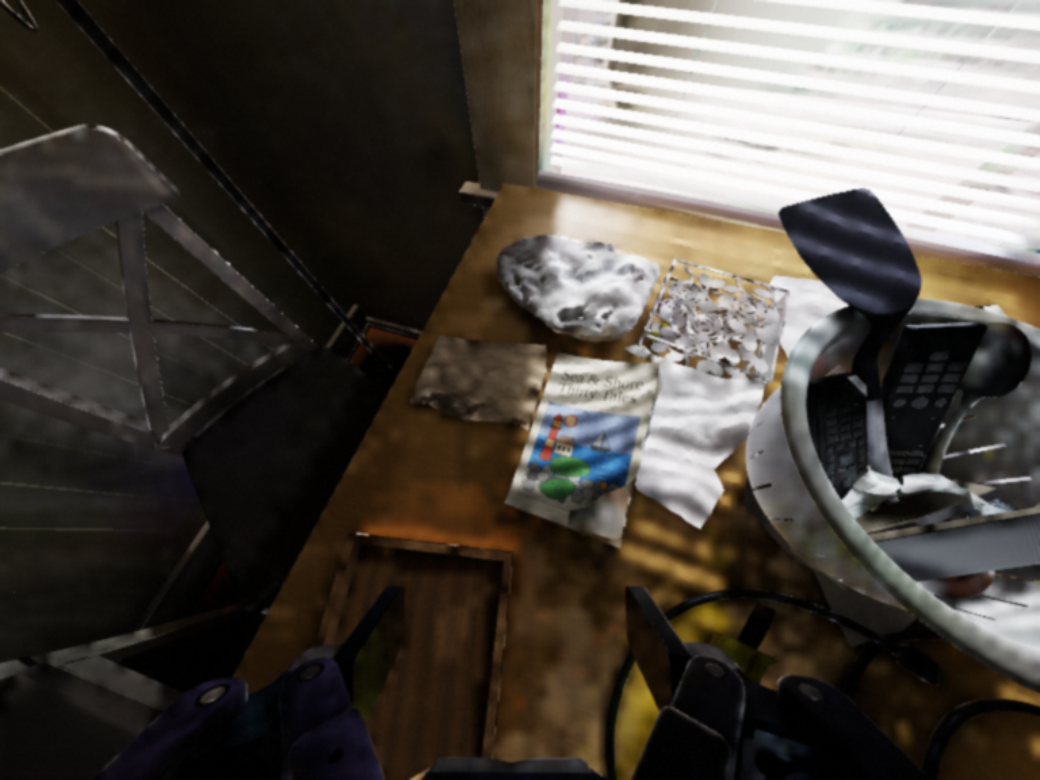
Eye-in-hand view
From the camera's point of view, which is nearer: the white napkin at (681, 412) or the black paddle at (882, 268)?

the black paddle

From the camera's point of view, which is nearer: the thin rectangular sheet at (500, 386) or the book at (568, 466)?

the book

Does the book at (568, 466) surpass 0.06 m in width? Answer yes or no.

yes

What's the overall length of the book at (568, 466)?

0.197 m

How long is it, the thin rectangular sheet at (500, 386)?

0.161 m

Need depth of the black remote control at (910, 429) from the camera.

0.279 m

